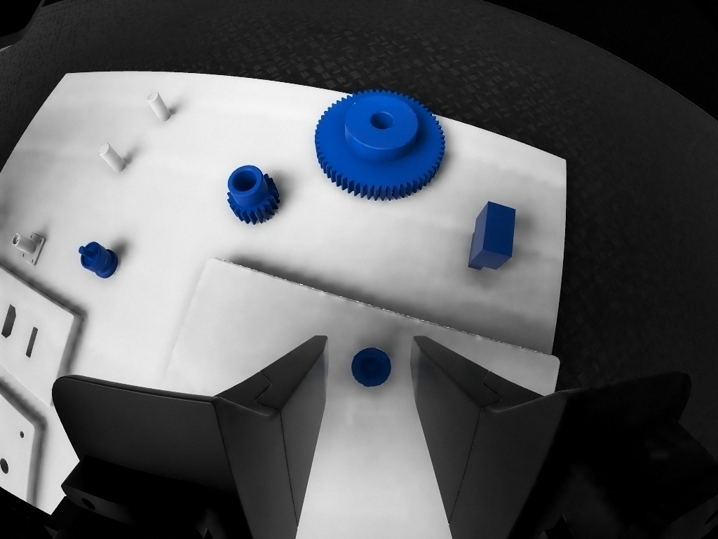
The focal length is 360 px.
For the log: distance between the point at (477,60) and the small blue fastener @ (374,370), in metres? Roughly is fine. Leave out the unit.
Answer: 0.21
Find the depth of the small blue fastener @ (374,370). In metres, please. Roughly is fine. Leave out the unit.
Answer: 0.11
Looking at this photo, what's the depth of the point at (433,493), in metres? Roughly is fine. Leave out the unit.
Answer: 0.11
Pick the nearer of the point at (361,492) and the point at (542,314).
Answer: point at (361,492)
